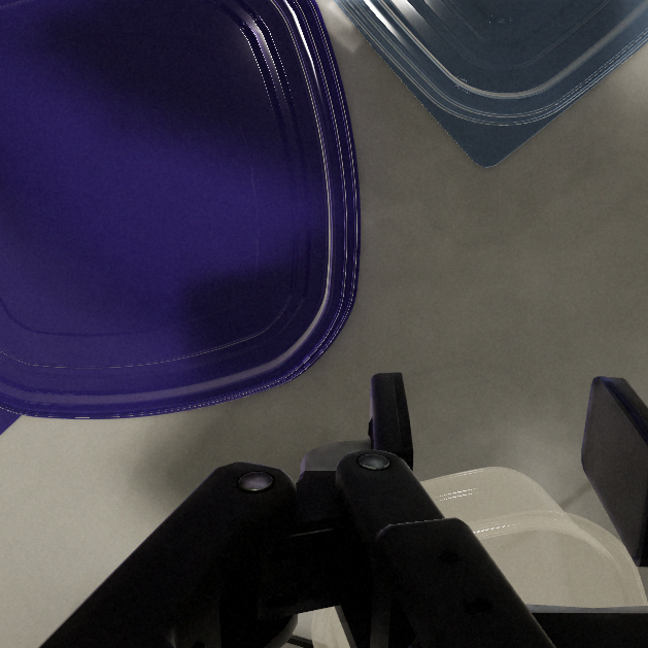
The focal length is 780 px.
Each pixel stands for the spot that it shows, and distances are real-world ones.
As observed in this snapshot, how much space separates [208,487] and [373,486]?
0.080ft

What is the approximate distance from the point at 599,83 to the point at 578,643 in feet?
0.716

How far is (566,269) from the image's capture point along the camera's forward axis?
28.5cm

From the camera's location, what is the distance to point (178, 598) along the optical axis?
0.307 ft

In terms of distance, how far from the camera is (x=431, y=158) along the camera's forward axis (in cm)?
27.1

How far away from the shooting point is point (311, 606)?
0.120 meters

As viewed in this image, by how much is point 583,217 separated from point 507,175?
1.26 inches

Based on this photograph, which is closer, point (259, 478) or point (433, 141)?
point (259, 478)

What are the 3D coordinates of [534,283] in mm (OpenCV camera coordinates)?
(77, -15, 287)

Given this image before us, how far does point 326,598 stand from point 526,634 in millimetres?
46

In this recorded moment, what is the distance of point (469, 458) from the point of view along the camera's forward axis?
0.312 m

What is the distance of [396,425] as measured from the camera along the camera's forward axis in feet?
0.458

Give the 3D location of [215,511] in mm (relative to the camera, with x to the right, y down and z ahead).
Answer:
(-15, 26, 111)

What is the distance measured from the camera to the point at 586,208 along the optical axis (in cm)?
27.7

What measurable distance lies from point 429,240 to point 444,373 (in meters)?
0.053

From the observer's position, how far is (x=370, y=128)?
268 mm

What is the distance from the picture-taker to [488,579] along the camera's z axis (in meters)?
0.089

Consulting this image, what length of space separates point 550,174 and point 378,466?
0.184m

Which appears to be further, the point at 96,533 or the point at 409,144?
the point at 96,533

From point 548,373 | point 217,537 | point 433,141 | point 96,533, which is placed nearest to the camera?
point 217,537

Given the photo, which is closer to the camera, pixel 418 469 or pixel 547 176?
pixel 547 176

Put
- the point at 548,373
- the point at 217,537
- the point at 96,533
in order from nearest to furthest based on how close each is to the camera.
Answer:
1. the point at 217,537
2. the point at 548,373
3. the point at 96,533

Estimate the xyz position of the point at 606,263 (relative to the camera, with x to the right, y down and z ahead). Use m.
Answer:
(0.102, -0.022, 0.284)
